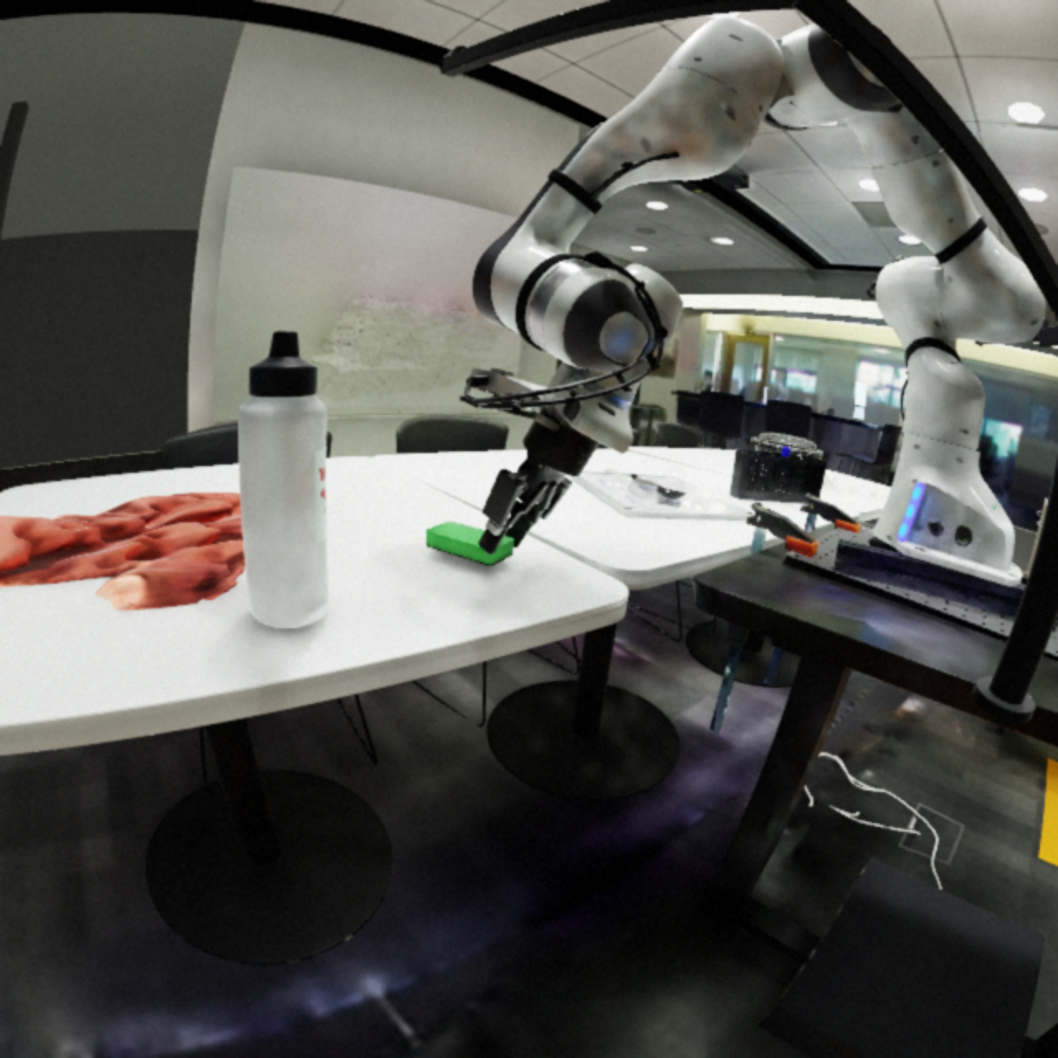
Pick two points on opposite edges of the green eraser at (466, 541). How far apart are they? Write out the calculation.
Actual span: about 11.1 cm
Opposite edges: (426, 530), (512, 555)
Span in the image = sqrt((512 - 426)^2 + (555 - 530)^2) = 90 px
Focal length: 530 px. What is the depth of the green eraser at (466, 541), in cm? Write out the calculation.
Distance from the camera = focal length * actual span / span in the image = 530 * 11.1 / 90 = 65.4 cm
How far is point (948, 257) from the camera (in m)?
0.416
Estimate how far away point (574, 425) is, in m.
0.495
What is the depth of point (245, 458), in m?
0.401
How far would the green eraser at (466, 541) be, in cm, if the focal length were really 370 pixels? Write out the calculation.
Distance from the camera = focal length * actual span / span in the image = 370 * 11.1 / 90 = 45.6 cm
